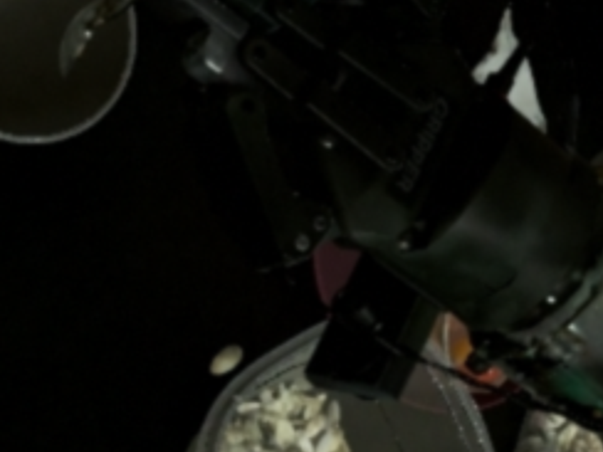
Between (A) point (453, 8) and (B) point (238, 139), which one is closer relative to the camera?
(B) point (238, 139)

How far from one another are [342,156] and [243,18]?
58 mm

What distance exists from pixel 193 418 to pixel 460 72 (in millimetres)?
355

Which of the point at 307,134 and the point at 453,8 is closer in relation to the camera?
the point at 307,134

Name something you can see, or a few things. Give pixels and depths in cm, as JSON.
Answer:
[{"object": "metal spoon", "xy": [70, 55], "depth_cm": 64.9}]

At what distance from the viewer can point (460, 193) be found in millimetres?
589

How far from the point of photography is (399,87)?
595 mm

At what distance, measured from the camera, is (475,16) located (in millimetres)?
1038

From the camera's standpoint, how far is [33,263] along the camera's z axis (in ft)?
2.876

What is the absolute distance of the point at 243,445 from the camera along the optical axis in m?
0.898

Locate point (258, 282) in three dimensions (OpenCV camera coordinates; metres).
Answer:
(-0.023, 0.031, 0.943)

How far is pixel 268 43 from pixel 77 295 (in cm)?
34.0

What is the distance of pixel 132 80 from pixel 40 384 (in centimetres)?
16.5

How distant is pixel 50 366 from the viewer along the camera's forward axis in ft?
2.876

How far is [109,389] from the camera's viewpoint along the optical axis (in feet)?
2.928

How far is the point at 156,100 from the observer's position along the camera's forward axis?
92.1cm

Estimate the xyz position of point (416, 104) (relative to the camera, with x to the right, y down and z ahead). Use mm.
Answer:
(40, -42, 598)
